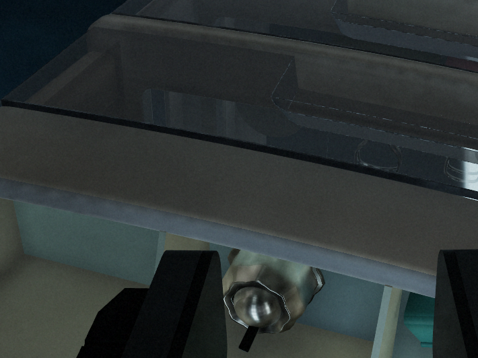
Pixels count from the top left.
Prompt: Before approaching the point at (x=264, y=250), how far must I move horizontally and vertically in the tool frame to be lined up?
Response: Left 0.6 inches, down 1.1 inches

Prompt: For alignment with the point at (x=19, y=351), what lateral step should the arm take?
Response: Left 3.2 inches

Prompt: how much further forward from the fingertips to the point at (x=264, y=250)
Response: 2.4 inches

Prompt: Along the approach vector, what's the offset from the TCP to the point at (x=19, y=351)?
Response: 2.9 inches

